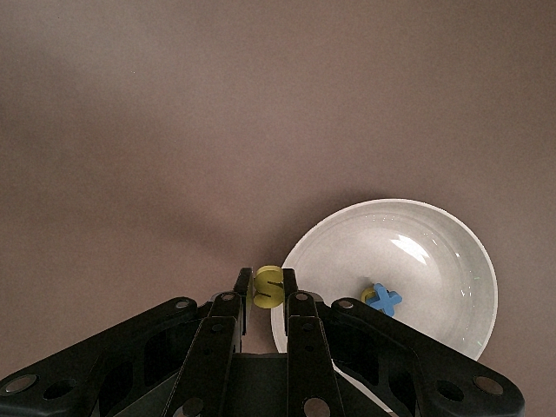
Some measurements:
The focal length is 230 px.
The distance between the lens and point [290, 226] is twenty-two centimetres.
In the real scene, point [210, 242] and point [312, 348] are separated by seventeen centimetres, point to point.
Of the two, point [312, 348] and point [146, 53], the farther is point [146, 53].
From the lens, point [547, 101] is about twenty-two centimetres away.
Of point [40, 146] and point [466, 361], the camera is closer to point [466, 361].
The distance from point [466, 361] to point [40, 146] is thirty-one centimetres.
The camera's distance to point [210, 242] comes out to twenty-two centimetres.
